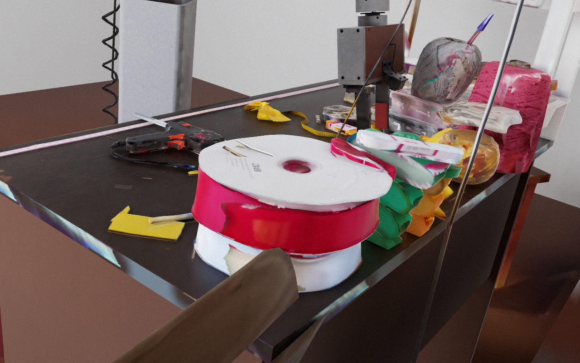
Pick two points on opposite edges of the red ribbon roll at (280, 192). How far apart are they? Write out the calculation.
True span ≈ 17.0 cm
Endpoints: (198, 179), (378, 208)
Span in the image = √((378 − 198)² + (208 − 179)²) = 182 px
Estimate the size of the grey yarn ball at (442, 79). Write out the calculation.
True span ≈ 11.7 cm
Endpoints: (435, 102), (457, 39)
Span in the image = √((457 − 435)² + (102 − 39)²) = 67 px
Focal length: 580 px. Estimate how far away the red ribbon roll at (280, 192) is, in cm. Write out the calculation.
Distance = focal length × true span ÷ span in the image = 580 × 17.0 ÷ 182 = 54.2 cm
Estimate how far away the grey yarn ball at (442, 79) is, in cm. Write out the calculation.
Distance = focal length × true span ÷ span in the image = 580 × 11.7 ÷ 67 = 101.3 cm
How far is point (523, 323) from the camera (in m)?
1.867
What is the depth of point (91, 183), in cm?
68.7
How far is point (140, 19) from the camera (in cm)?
125.6
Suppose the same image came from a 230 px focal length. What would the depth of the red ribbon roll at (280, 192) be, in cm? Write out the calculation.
Distance = focal length × true span ÷ span in the image = 230 × 17.0 ÷ 182 = 21.5 cm
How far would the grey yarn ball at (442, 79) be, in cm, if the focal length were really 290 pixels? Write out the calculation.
Distance = focal length × true span ÷ span in the image = 290 × 11.7 ÷ 67 = 50.6 cm
